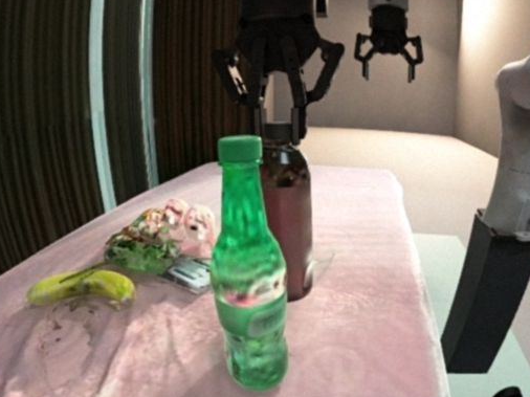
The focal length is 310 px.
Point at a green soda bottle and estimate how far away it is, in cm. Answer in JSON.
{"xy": [237, 264], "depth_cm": 21.5}
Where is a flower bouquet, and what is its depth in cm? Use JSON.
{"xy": [188, 218], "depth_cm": 46.8}
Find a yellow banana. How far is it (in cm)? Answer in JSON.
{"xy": [43, 288], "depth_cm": 33.3}
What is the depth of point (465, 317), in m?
0.684
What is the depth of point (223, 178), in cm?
21.3
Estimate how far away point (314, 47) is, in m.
0.268
